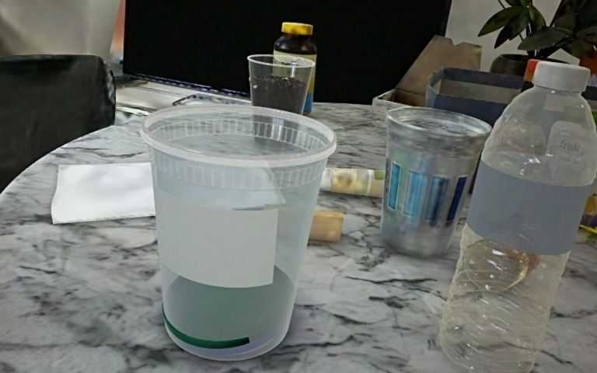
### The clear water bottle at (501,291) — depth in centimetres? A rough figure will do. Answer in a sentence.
The distance from the camera to the clear water bottle at (501,291) is 31 cm.

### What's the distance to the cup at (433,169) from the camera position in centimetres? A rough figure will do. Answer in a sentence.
The distance between the lens and the cup at (433,169) is 45 cm.

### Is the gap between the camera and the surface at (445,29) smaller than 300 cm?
yes

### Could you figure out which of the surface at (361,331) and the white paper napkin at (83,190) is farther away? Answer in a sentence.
Of the surface at (361,331) and the white paper napkin at (83,190), the one sitting further away is the white paper napkin at (83,190).

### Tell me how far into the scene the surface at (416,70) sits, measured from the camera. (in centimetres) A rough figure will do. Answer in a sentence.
The surface at (416,70) appears at a camera distance of 131 cm.

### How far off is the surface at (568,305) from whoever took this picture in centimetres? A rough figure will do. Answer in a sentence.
The estimated depth of the surface at (568,305) from the camera is 43 cm.

